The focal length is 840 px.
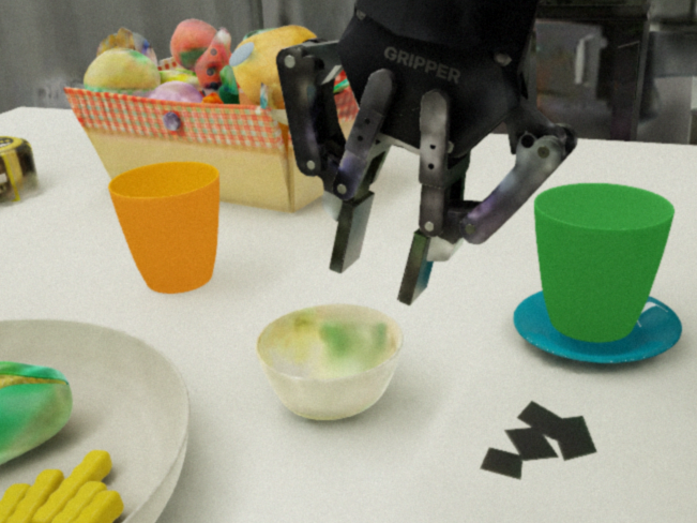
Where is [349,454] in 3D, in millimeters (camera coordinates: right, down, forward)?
(1, 99, 430)

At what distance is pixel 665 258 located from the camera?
61.6 cm

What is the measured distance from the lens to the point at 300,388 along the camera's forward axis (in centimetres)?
43.3

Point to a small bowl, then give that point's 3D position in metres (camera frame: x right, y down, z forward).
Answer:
(321, 346), at (-0.016, 0.050, 0.500)

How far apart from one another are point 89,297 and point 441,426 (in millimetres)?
297

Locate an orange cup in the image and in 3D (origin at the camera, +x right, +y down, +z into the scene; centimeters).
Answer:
(160, 241), at (-13.0, -1.4, 58.2)

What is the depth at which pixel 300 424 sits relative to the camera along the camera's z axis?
45.6 centimetres

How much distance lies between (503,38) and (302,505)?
22.9 centimetres

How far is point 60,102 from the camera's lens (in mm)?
1677

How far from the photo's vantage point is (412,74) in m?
0.352

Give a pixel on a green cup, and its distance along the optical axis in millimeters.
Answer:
(587,253), 465 millimeters

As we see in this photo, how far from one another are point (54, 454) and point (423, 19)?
0.291 meters

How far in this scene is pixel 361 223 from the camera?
0.408 metres

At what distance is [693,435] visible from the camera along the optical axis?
428 millimetres

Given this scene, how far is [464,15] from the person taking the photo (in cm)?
31.4

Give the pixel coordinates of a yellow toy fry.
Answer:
(93, 461)

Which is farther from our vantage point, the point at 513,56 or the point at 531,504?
the point at 531,504

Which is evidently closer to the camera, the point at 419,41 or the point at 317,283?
the point at 419,41

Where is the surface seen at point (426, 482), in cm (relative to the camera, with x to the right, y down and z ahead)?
(3.8, 10.7, 40.7)

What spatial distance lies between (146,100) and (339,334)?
1.160ft
